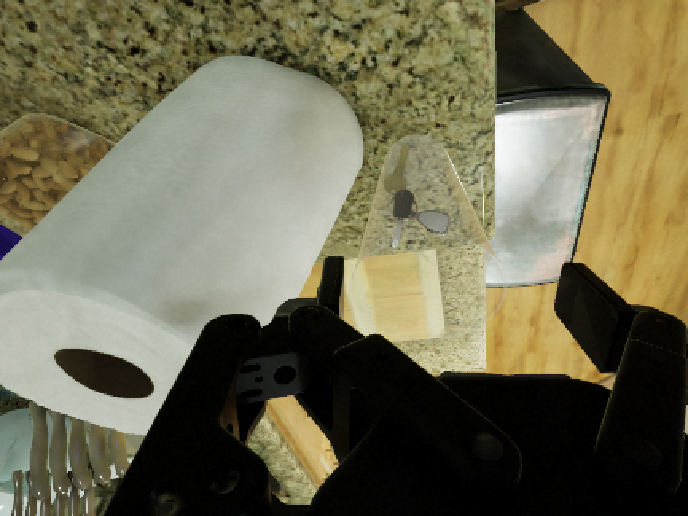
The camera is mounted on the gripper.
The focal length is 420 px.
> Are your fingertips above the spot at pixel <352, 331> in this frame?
yes
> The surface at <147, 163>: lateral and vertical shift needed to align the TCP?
left by 156mm, then up by 26mm
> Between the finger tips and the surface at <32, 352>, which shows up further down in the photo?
the surface at <32, 352>
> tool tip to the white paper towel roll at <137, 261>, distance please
138mm
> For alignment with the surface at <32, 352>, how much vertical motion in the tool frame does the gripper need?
down by 53mm
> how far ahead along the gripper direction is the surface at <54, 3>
253mm
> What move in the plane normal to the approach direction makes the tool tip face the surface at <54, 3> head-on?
left by 301mm, then up by 130mm
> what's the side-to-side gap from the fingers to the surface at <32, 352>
left by 194mm
